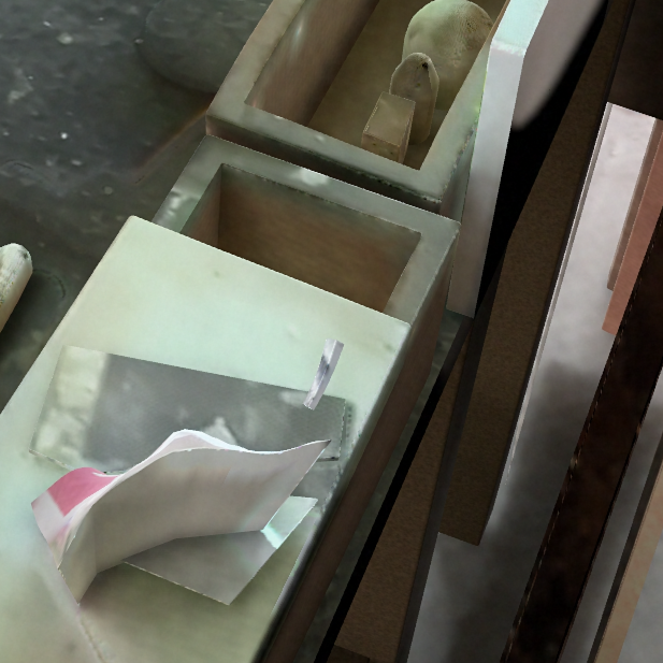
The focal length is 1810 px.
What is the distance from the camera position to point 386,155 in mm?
821

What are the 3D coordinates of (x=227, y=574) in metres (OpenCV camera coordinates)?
(-0.035, 0.081, 0.603)

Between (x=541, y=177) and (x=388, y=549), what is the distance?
0.334 metres

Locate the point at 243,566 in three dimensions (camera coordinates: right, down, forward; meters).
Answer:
(-0.029, 0.079, 0.605)

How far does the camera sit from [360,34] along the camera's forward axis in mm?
905

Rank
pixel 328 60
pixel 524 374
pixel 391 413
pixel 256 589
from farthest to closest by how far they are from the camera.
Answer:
pixel 524 374
pixel 328 60
pixel 391 413
pixel 256 589

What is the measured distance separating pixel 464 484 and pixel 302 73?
96.9 cm

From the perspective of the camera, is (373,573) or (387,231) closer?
(387,231)

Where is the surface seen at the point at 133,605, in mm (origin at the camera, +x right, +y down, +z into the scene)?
(-65, 90, 598)

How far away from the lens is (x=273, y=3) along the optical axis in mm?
813

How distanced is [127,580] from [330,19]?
1.171ft

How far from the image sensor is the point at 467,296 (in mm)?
835

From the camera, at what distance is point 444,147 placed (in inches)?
30.30

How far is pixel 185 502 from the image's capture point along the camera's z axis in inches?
23.03

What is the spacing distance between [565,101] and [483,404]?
761 mm

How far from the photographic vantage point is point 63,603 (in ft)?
1.958

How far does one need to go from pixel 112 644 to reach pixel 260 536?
2.45 inches

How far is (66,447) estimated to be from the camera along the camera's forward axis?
0.632 metres

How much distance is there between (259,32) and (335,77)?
0.295 feet

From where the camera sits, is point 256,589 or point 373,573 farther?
point 373,573

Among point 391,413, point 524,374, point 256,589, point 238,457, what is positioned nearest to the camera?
point 238,457

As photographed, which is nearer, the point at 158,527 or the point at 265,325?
the point at 158,527

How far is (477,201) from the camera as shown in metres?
0.779
